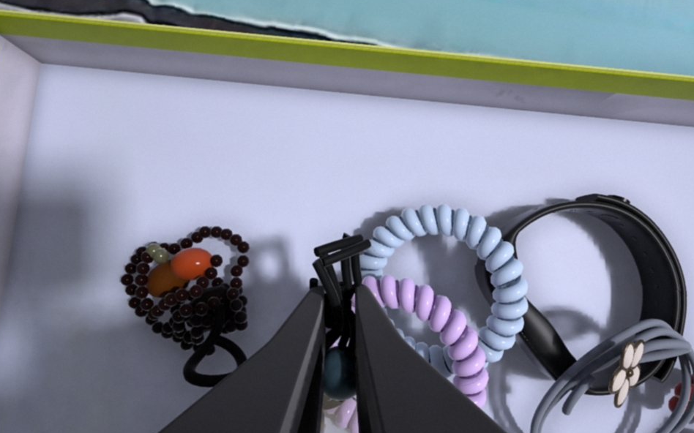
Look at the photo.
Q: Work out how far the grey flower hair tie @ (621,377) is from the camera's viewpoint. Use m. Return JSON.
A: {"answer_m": 0.108}
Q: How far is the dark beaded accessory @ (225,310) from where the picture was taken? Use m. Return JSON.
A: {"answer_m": 0.133}
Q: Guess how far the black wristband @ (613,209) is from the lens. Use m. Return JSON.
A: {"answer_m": 0.128}
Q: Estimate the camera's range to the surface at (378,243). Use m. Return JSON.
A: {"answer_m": 0.132}
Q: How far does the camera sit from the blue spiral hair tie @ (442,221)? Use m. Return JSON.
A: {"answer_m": 0.124}
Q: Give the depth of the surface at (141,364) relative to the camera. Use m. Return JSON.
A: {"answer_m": 0.143}
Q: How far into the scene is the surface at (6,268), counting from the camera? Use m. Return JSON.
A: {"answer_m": 0.145}
